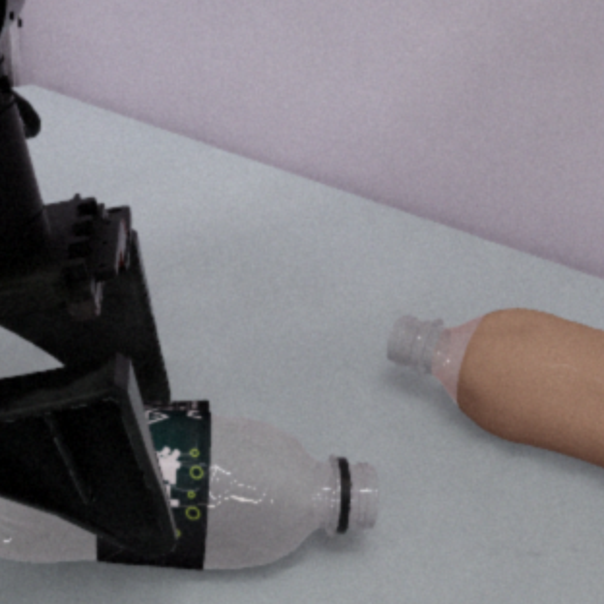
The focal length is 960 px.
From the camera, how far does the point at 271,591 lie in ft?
1.22

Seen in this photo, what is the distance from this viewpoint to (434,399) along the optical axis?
51.7 centimetres

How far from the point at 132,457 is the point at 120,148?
1.936 feet

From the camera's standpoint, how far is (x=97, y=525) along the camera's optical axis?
1.037ft

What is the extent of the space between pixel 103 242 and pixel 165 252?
329 millimetres

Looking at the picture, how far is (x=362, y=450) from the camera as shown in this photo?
1.533 feet

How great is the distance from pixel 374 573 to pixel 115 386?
0.541 feet

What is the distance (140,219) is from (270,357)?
0.21 meters

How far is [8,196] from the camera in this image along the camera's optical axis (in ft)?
0.98

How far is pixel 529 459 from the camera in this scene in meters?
0.47

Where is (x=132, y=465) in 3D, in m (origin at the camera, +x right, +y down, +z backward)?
(-0.055, 0.053, -0.308)

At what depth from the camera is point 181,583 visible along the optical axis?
0.37 metres

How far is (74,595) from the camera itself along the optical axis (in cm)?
35.9

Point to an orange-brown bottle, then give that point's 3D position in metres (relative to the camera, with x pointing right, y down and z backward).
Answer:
[529,392], at (0.105, 0.042, -0.453)

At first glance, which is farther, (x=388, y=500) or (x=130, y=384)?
(x=388, y=500)

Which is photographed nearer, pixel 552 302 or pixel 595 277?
pixel 552 302

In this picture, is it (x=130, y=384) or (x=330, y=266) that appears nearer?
(x=130, y=384)

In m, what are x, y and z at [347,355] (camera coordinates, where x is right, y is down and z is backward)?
(0.025, 0.030, -0.551)
